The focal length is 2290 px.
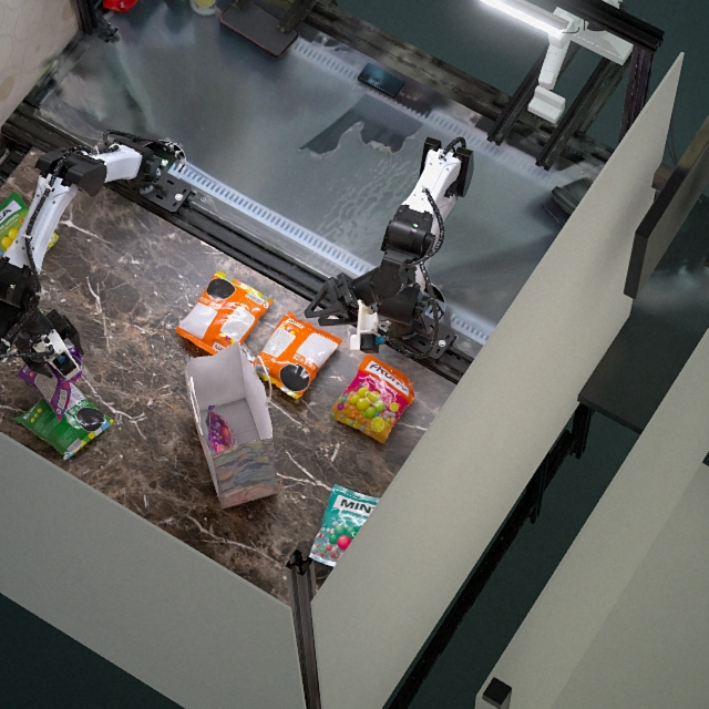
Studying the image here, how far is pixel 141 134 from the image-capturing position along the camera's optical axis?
15.162 feet

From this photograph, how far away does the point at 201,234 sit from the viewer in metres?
4.528

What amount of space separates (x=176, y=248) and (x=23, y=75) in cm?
48.5

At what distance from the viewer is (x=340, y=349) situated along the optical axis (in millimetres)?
4416

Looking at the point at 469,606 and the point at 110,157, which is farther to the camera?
the point at 469,606

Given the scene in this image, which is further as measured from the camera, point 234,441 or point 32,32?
point 32,32

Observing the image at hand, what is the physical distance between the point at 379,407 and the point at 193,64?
0.872 meters

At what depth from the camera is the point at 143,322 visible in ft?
14.593

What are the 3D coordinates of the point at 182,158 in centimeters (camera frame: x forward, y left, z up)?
(460.2, 34.6, 39.3)

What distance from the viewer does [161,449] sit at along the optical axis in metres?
4.335

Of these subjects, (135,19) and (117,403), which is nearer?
(117,403)

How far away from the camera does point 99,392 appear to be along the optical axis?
14.392ft

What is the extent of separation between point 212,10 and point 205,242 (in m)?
0.538

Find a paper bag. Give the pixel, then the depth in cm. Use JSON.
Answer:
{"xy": [234, 371], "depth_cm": 424.8}

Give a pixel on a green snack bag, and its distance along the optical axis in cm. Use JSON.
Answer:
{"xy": [47, 425], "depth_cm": 431.2}

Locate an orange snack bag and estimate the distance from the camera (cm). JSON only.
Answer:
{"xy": [223, 300], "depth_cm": 442.3}

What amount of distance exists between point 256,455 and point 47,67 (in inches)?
42.05

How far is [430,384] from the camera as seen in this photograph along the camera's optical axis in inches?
172.47

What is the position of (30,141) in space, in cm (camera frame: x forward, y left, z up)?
(462.5, 65.5, 43.1)

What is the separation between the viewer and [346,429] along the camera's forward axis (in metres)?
4.345
